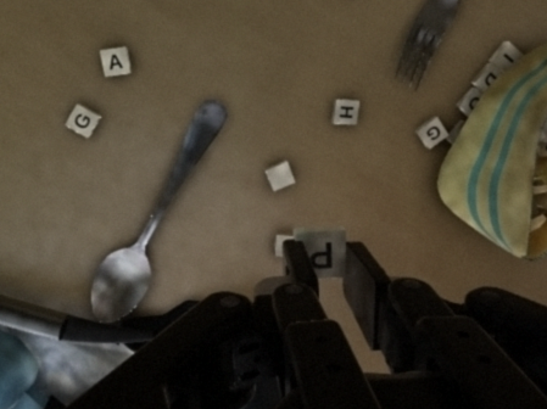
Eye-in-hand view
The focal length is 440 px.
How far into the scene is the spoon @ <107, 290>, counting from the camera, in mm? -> about 352 mm
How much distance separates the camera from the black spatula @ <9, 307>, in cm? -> about 32.1 cm
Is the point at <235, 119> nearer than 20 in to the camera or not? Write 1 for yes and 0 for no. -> 1
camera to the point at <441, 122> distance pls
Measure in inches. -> about 14.3 in
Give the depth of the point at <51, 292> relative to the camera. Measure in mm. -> about 353 mm
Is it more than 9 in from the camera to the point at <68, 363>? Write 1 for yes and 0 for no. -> 1
